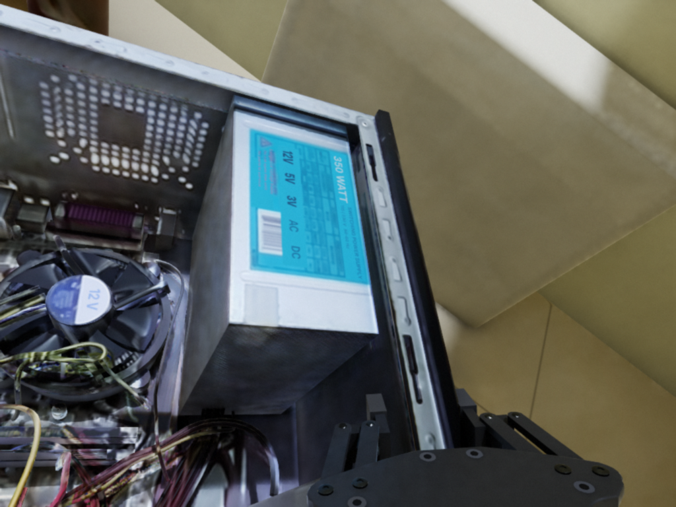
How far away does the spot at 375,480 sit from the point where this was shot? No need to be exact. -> Its depth is about 13 centimetres.
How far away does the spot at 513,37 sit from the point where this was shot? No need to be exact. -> Its depth is about 29 centimetres.
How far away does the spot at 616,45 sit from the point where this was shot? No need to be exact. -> Its depth is about 36 centimetres.
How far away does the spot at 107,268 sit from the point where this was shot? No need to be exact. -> Its depth is about 28 centimetres.
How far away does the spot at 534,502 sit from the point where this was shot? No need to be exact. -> Its depth is about 11 centimetres.
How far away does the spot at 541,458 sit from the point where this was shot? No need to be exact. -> Its depth is about 13 centimetres.
